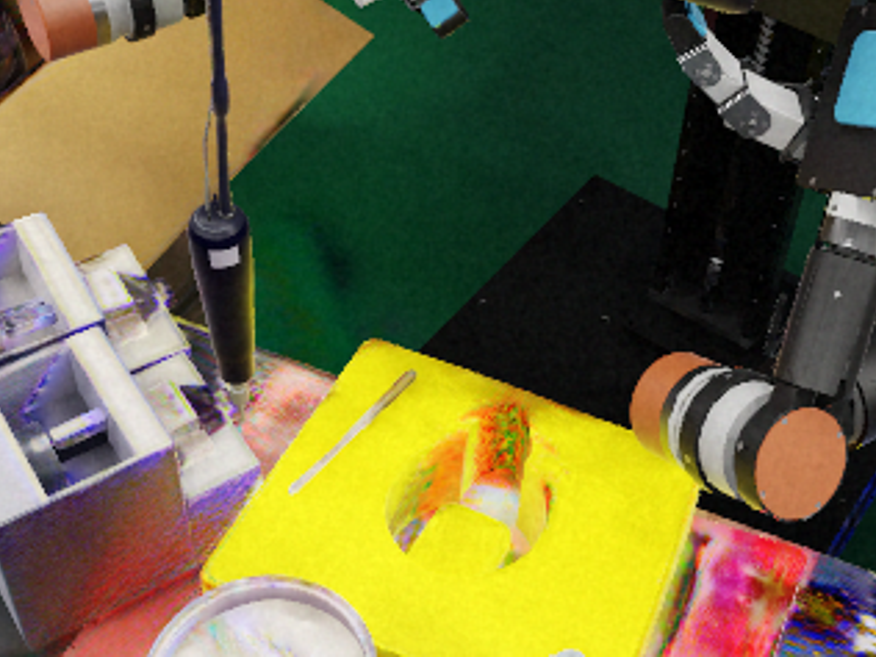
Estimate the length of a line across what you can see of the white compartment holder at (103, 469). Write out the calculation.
Physical size ≈ 18.4 cm
Endpoints: (43, 349), (161, 584)
Size in pixels = √((161 - 43)² + (584 - 349)²) = 263 px
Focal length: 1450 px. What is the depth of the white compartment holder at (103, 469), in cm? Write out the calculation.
Distance from the camera = focal length × physical size / size in pixels = 1450 × 18.4 / 263 = 101.4 cm
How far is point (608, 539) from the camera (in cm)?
99.8
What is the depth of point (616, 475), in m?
1.039
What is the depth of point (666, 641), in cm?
103.7
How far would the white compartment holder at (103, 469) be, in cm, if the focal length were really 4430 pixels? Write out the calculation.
Distance from the camera = focal length × physical size / size in pixels = 4430 × 18.4 / 263 = 309.9 cm
